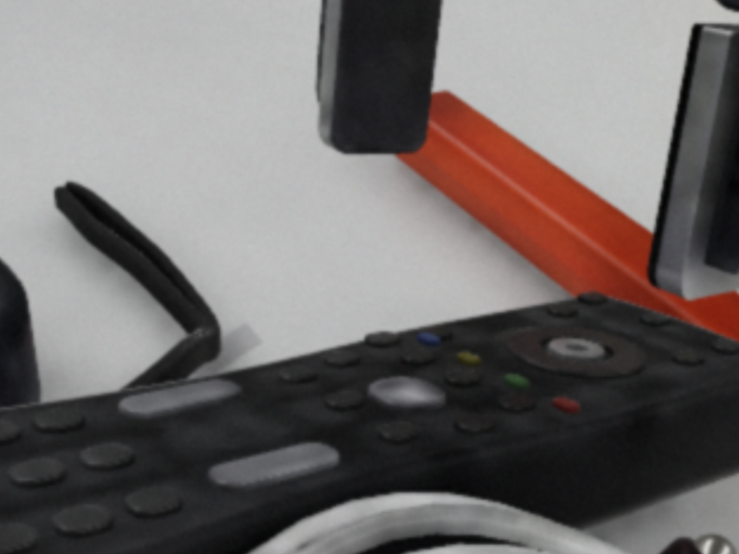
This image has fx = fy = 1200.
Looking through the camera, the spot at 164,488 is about 14.6 cm away.
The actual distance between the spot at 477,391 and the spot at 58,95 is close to 21.1 cm.
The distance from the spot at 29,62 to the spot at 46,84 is 1.6 cm.
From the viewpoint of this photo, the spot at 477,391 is 18.8 cm away.
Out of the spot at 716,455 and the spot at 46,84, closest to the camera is the spot at 716,455.
